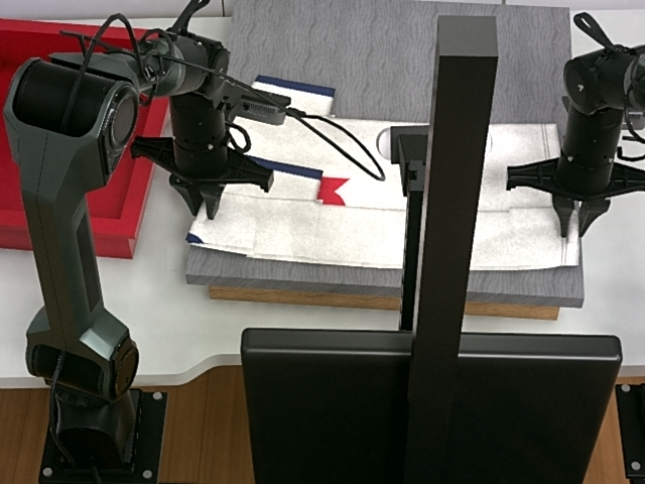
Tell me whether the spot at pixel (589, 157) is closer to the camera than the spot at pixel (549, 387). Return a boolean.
false
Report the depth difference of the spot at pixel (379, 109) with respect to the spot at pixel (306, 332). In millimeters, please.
676 millimeters behind.
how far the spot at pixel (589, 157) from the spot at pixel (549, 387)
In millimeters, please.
441 millimeters or so.
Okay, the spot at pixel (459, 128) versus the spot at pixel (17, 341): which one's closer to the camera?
The spot at pixel (459, 128) is closer.
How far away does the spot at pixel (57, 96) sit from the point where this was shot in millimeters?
It's roughly 1062 millimeters from the lens.
